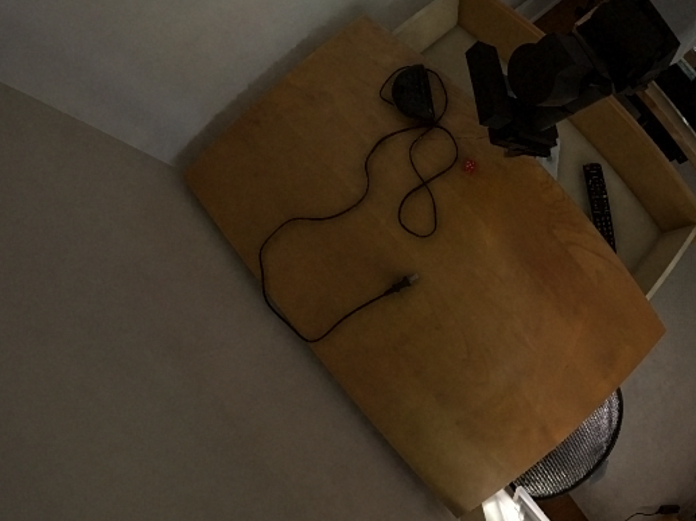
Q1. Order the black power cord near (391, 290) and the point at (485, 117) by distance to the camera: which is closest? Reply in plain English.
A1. Comparing how far the black power cord near (391, 290) and the point at (485, 117) are from the camera, the nearer is the point at (485, 117).

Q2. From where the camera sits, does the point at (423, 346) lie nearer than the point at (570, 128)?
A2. yep

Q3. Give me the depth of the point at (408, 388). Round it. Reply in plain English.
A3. The distance between the lens and the point at (408, 388) is 0.56 m.

